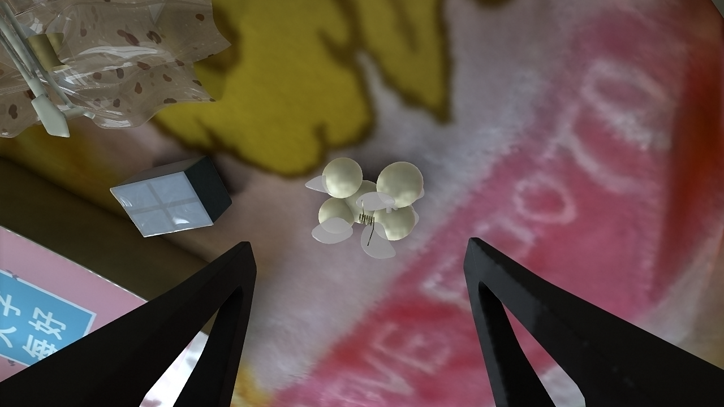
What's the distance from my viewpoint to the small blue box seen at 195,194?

around 152 millimeters

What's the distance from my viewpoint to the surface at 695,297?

around 178 millimeters

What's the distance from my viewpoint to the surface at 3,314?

around 229 millimeters

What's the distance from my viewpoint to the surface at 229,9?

around 138 millimeters

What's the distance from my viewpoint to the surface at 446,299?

around 205 millimeters

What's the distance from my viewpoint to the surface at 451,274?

around 195 millimeters

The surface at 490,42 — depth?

around 146 millimeters

